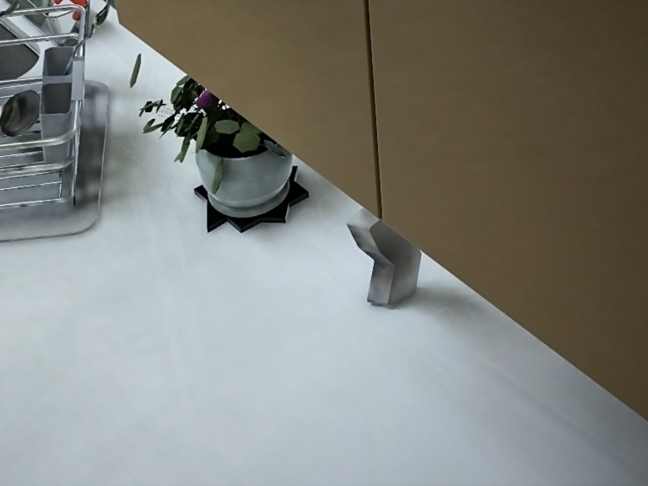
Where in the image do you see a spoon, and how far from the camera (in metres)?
(26, 113), 1.929 metres

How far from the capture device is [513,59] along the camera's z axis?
85.4 centimetres

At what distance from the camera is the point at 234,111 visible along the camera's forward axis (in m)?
1.770

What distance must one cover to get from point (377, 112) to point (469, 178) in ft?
0.320

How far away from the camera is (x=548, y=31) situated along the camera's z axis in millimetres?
814

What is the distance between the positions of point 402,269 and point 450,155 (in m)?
0.693

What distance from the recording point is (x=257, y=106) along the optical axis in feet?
3.833

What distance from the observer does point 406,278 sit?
5.454ft

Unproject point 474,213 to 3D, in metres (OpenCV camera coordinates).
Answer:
(0.102, -0.020, 0.969)

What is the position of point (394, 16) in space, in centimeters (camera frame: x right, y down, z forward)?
(4.6, -14.9, 93.9)

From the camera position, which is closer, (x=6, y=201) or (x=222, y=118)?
(x=222, y=118)

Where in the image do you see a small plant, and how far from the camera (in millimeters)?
[234,148], 1767 millimeters

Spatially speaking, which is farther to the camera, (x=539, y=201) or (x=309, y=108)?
(x=309, y=108)

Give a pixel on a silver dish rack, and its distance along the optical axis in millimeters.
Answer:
(0,170), 1781 millimeters

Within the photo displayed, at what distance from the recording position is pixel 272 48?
1.101 metres

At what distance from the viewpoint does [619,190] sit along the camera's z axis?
827 mm

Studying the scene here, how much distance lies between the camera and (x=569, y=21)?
2.608 ft

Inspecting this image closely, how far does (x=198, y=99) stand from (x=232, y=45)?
22.41 inches

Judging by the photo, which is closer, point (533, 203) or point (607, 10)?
point (607, 10)

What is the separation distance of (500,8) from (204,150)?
945 mm
